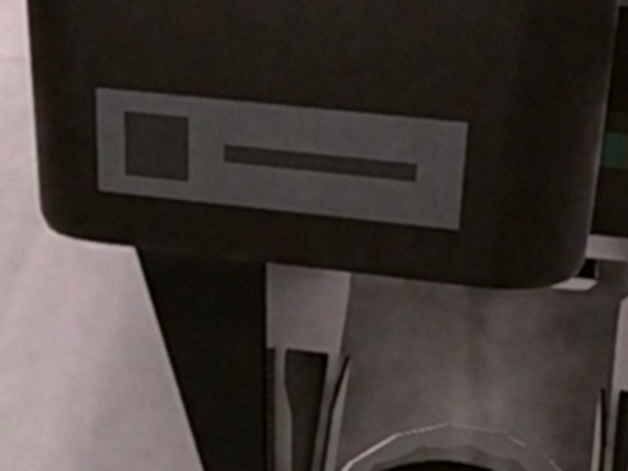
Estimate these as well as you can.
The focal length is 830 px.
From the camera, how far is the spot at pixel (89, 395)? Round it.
20 centimetres
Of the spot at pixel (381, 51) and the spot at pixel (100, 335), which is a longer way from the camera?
The spot at pixel (100, 335)
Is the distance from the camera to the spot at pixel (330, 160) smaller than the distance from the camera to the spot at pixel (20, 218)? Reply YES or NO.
YES
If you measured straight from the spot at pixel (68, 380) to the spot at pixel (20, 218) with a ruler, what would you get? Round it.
5 centimetres
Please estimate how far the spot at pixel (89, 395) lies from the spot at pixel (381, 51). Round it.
16 centimetres
